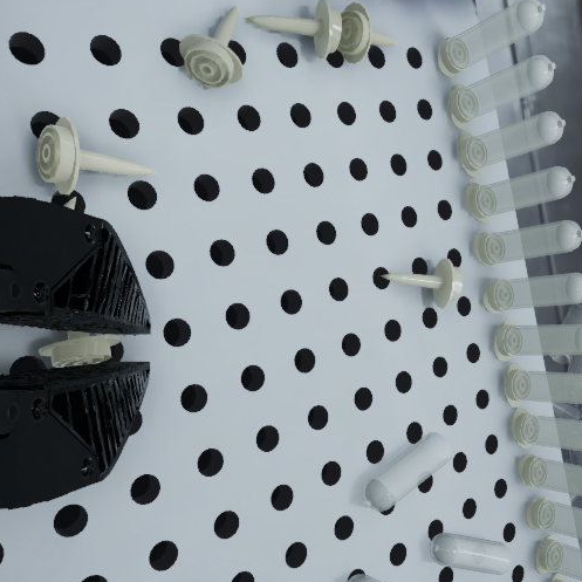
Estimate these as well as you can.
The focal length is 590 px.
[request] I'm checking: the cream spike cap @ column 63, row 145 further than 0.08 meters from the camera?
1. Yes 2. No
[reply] 1
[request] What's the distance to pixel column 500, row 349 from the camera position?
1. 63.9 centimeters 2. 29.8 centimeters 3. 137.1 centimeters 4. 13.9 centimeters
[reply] 2
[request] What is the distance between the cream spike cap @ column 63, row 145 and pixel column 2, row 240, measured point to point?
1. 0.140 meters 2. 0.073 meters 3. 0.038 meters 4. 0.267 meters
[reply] 2
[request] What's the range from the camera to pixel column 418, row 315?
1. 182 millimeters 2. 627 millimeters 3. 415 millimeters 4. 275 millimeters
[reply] 4
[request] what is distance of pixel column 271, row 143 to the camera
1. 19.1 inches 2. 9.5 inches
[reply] 2
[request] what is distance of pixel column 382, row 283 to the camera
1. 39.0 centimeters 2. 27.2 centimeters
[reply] 2
